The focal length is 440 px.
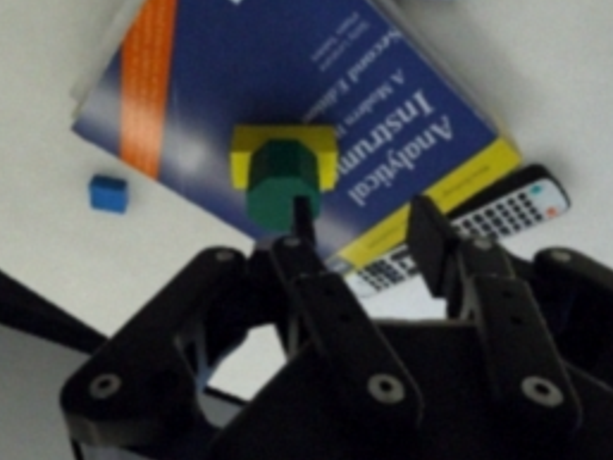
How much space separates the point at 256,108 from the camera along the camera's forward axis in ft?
0.876

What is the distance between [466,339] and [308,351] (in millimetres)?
33

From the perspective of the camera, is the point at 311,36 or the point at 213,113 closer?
the point at 311,36

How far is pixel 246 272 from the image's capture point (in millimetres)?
121

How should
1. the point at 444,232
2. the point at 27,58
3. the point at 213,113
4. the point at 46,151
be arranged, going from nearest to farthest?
the point at 444,232, the point at 213,113, the point at 27,58, the point at 46,151

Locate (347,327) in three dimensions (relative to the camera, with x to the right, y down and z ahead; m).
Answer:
(0.007, 0.019, 0.087)

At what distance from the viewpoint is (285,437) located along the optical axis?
0.073 meters

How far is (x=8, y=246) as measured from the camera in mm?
446

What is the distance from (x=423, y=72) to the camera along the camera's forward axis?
25.7cm

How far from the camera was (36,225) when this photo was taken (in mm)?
421

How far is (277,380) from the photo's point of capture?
0.275 feet

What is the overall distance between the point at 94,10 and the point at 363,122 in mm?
187

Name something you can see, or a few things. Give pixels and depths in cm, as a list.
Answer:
- green octagonal block [270, 194]: 22.9 cm

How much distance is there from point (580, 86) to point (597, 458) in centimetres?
30.8

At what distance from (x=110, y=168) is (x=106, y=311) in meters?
0.240

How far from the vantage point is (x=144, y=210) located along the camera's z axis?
405mm

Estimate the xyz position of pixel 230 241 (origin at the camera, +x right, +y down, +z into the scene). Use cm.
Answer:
(-7.9, 1.1, 43.6)

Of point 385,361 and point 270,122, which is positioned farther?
point 270,122
